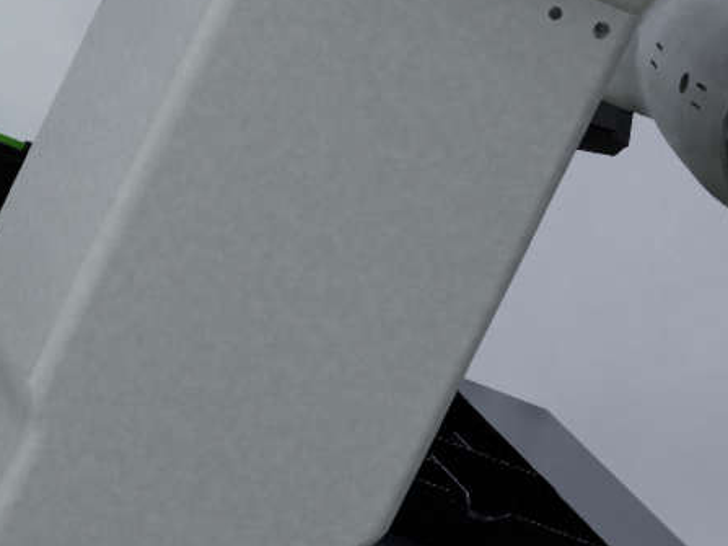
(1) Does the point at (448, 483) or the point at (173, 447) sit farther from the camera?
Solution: The point at (448, 483)
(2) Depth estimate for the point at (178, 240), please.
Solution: 3.72 meters
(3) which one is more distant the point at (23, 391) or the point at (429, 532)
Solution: The point at (429, 532)
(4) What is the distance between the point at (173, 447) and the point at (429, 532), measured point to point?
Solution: 0.64 meters
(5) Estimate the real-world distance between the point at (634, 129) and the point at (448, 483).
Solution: 0.49 meters
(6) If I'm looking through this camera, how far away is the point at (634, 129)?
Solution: 4.85 meters
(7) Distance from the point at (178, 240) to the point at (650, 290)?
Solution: 1.20 meters
